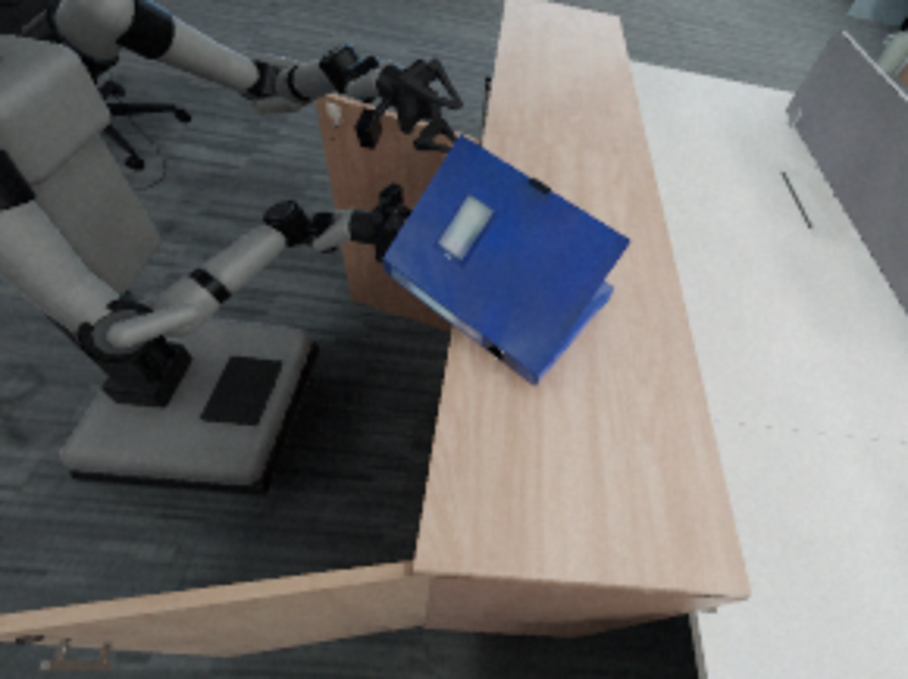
Edge to edge, the blue folder at [549, 255] spans 0.333 metres.
The depth of the blue folder at [549, 255] is 0.680 metres.
